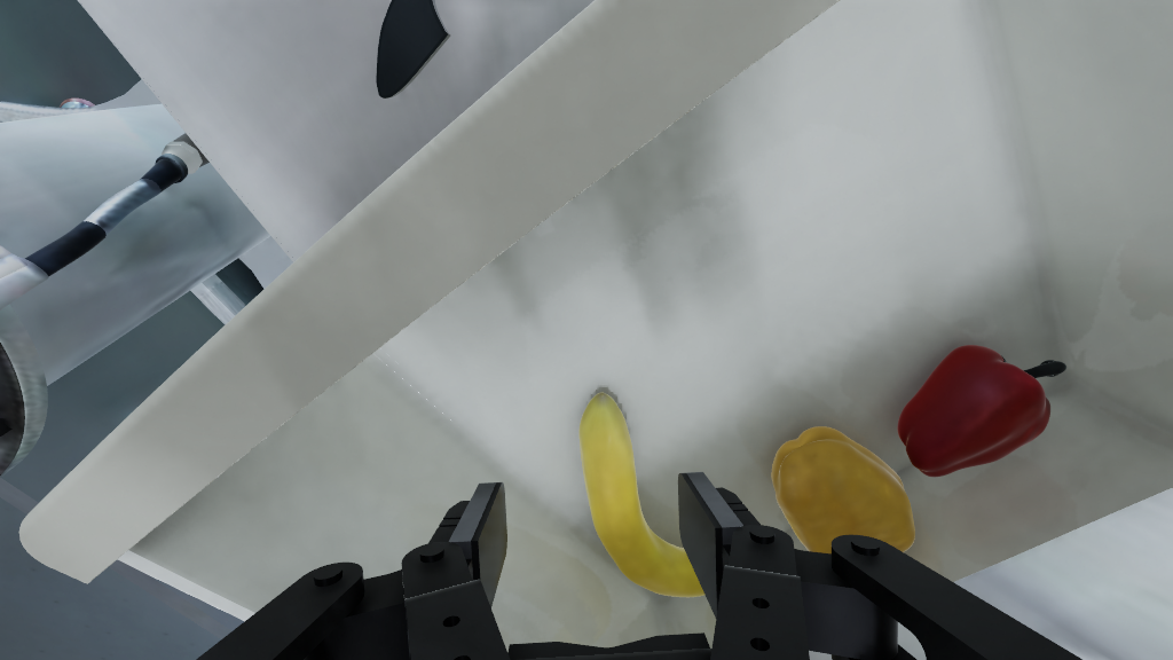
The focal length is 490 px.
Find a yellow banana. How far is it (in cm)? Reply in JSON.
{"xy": [605, 470], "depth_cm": 28.7}
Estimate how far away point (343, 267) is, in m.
0.105
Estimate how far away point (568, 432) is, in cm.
30.8
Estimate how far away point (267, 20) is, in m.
0.212
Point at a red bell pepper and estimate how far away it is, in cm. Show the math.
Pixel: (981, 400)
Edge pixels: (967, 467), (991, 349)
Apparent span = sqrt((991 - 967)**2 + (467 - 349)**2) = 120 px
True span ~ 7.0 cm
Depth = focal length * true span / apparent span = 490 * 7.0 / 120 = 28.6 cm
